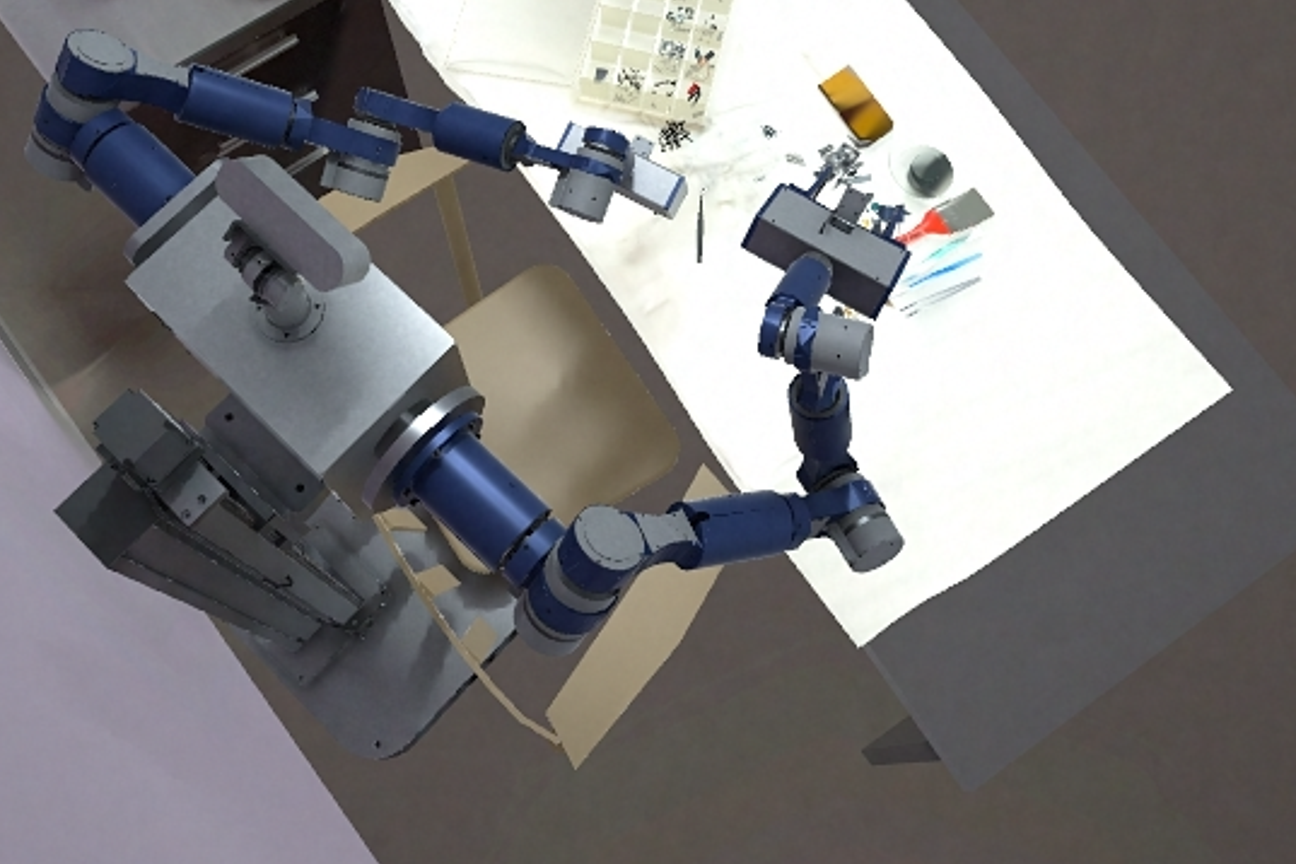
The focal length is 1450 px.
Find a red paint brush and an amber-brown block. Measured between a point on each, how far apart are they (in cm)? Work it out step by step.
Red paint brush: at (956, 208), depth ≈ 198.7 cm
Amber-brown block: at (860, 117), depth ≈ 202.0 cm
Offset in the image plane ≈ 18.0 cm
Depth offset = 202.0 - 198.7 = 3.3 cm
Total distance = √(offset in the image plane² + depth offset²) = √(18.0² + 3.3²) = 18.3 cm
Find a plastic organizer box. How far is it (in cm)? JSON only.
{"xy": [619, 1], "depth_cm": 211.4}
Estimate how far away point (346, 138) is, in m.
1.644
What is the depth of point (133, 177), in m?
1.500
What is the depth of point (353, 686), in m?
2.211
